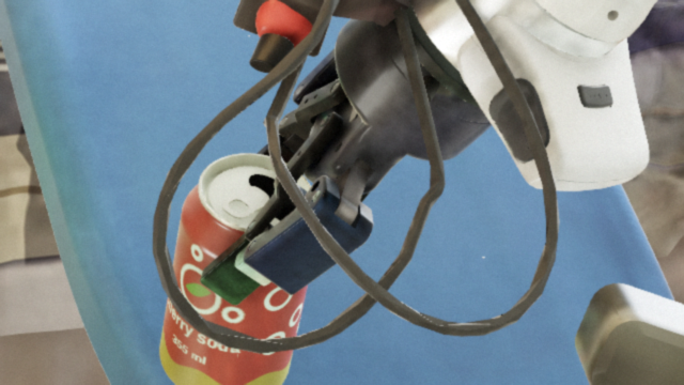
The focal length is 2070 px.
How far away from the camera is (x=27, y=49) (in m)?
1.28

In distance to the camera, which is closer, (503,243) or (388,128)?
(388,128)

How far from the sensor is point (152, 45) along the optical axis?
1.29 meters

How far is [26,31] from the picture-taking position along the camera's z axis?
1.29 metres

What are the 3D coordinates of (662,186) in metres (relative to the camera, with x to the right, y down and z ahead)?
(0.338, -0.006, 2.183)

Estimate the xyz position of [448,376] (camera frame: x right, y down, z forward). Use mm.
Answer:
(58, 101, 1127)

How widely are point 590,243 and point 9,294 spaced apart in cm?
81.4

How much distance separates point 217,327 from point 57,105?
50.9cm

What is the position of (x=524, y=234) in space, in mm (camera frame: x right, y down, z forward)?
(108, 25, 1228)

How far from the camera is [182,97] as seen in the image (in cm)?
126.0

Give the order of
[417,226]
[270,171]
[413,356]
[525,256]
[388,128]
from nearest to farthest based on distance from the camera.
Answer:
[417,226], [388,128], [270,171], [413,356], [525,256]

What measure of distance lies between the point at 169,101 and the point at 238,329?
0.33 meters

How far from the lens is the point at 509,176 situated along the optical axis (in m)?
1.27

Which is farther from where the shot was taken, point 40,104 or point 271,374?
point 40,104

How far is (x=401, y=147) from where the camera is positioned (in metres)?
0.87

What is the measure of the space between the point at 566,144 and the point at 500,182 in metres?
0.46

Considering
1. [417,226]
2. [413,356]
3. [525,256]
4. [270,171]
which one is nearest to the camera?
[417,226]

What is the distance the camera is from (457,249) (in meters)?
1.21

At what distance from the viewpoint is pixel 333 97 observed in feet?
2.99

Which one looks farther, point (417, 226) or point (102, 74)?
point (102, 74)

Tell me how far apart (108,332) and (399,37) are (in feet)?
1.15

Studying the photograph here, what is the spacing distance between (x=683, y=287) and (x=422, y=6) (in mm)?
1615

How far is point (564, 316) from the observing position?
118.3 centimetres
